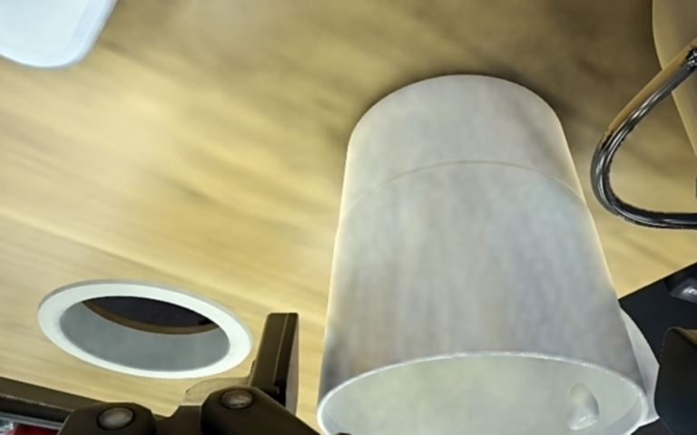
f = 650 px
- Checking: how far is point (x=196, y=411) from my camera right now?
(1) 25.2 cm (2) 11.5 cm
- 2
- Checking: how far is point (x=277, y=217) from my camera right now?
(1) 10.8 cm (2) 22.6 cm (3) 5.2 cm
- 2
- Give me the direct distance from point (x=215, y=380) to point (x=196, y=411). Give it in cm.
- 1.1 cm
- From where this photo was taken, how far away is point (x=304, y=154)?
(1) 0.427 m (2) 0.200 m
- 2
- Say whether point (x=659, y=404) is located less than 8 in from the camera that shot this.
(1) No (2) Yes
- 2
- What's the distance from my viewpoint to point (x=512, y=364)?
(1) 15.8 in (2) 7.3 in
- 2
